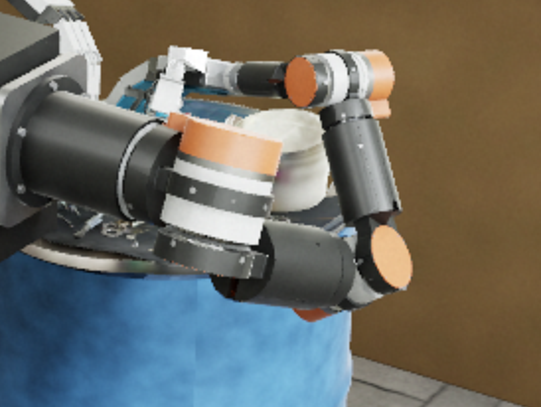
the spot at pixel column 81, row 402 range from camera: 4.3 m
the spot at pixel column 151, row 275 camera range: 4.2 m
estimated depth of the spot at pixel column 342, row 66: 4.0 m
depth difference (the spot at pixel column 285, row 135 farther than the spot at pixel column 0, row 56): 0.7 m
distance from the spot at pixel column 113, row 273 to the spot at pixel column 81, row 402: 0.2 m
estimated depth of the spot at pixel column 247, row 242: 3.7 m
